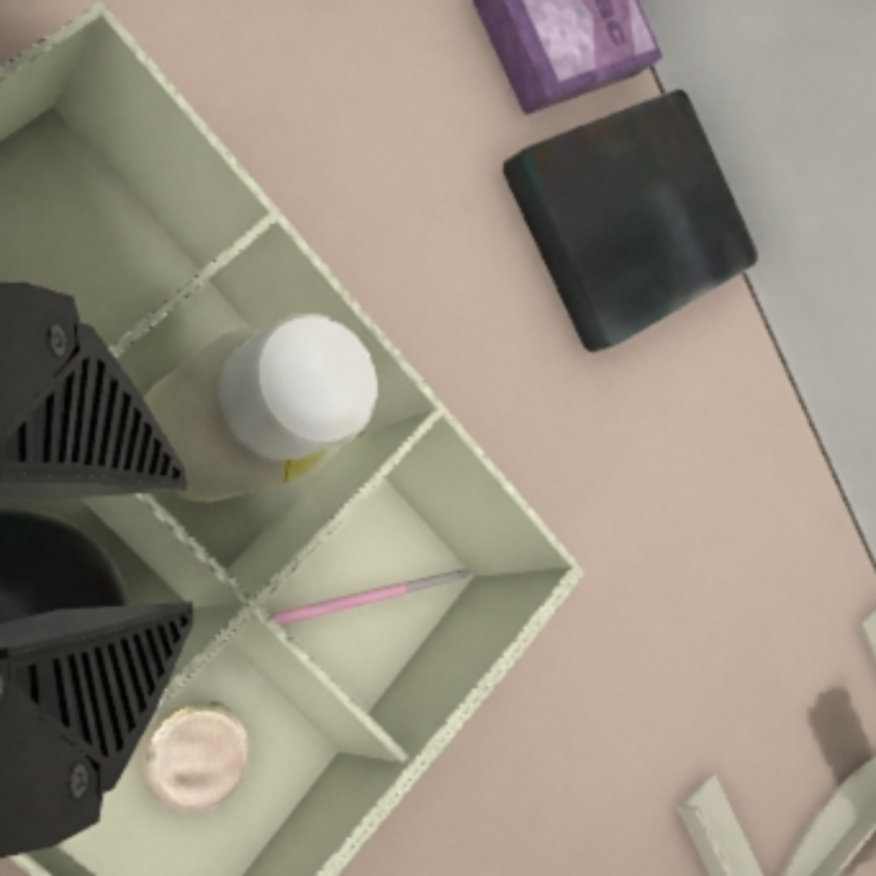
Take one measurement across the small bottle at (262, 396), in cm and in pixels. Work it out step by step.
Physical size ~ 4.5 cm
Edge pixels: (244, 328), (286, 482)
Size in the image = sqrt((286 - 244)**2 + (482 - 328)**2) = 160 px
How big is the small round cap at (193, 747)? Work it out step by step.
Physical size ~ 3.2 cm
Edge pixels: (193, 703), (193, 814)
Size in the image = 814 - 703 = 111 px
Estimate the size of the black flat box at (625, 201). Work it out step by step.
Physical size ~ 8.7 cm
Edge pixels: (591, 123), (674, 310)
Size in the image = sqrt((674 - 591)**2 + (310 - 123)**2) = 205 px
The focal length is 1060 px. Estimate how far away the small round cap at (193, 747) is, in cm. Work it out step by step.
Distance = focal length * physical size / size in the image = 1060 * 3.2 / 111 = 30.6 cm
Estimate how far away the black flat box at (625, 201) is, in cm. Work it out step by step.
Distance = focal length * physical size / size in the image = 1060 * 8.7 / 205 = 45.0 cm
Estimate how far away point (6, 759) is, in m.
0.138
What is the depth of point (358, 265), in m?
0.395
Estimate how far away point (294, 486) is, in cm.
36.3
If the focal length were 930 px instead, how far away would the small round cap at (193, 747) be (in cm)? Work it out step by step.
Distance = focal length * physical size / size in the image = 930 * 3.2 / 111 = 26.8 cm
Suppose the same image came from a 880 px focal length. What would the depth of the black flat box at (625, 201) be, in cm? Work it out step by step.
Distance = focal length * physical size / size in the image = 880 * 8.7 / 205 = 37.3 cm
